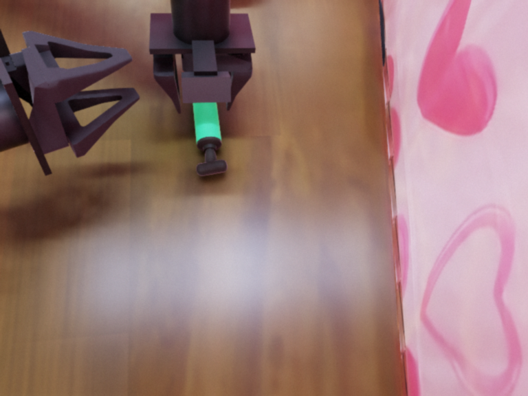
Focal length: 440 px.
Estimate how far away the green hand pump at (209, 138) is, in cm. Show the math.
True span ≈ 2.9 cm
Opposite edges: (196, 139), (221, 138)
Span in the image = √((221 − 196)² + (139 − 138)²) = 25 px
Depth = focal length × true span ÷ span in the image = 440 × 2.9 ÷ 25 = 51.0 cm
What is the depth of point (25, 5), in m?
0.585
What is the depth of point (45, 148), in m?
0.361
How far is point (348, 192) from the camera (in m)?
0.534
